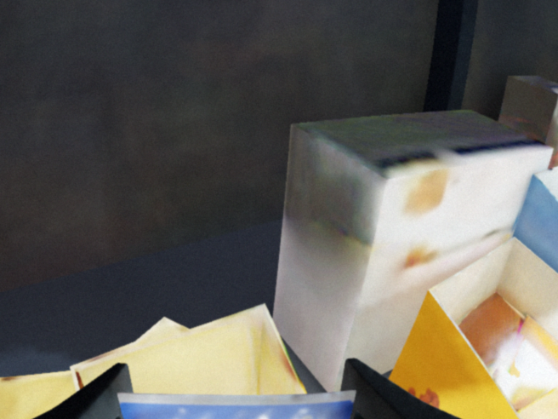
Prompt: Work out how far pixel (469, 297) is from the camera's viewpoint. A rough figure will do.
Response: 10 in, roughly.

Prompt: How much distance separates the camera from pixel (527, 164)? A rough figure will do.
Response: 10 in.

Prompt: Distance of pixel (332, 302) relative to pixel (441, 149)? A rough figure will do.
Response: ~4 in

